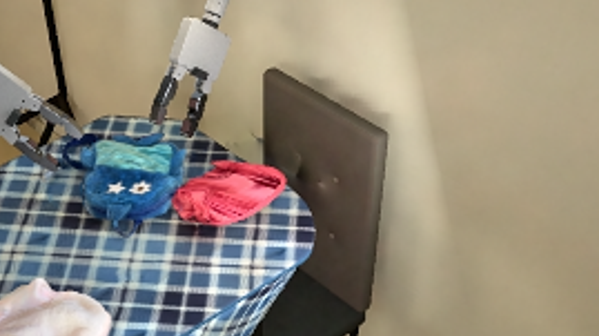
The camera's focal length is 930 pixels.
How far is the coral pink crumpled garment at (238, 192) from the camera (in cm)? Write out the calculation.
True size ≈ 27.5 cm
Endpoints: (175, 192), (280, 192)
Size in the image = 280 - 175 = 105 px
Distance = focal length × true size / size in the image = 930 × 27.5 / 105 = 243.6 cm
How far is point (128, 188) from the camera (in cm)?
242.0
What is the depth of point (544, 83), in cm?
194.9
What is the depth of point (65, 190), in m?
2.479
